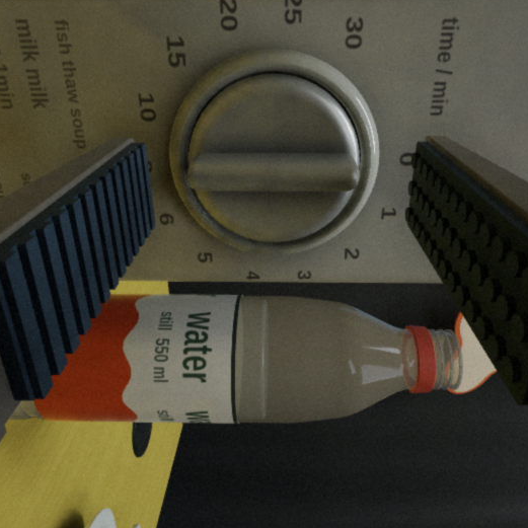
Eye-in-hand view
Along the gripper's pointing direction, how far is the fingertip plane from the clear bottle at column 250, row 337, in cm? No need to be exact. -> 6 centimeters.
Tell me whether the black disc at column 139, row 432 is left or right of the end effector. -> Left.
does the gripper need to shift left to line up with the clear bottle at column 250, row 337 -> Yes.
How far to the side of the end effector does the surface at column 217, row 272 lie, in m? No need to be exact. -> Left by 0.02 meters.
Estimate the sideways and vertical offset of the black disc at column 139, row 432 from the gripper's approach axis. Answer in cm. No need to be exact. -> Left by 13 centimeters, down by 32 centimeters.
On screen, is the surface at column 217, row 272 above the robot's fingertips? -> No.
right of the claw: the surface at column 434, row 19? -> Yes.
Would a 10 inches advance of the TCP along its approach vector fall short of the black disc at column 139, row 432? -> No.
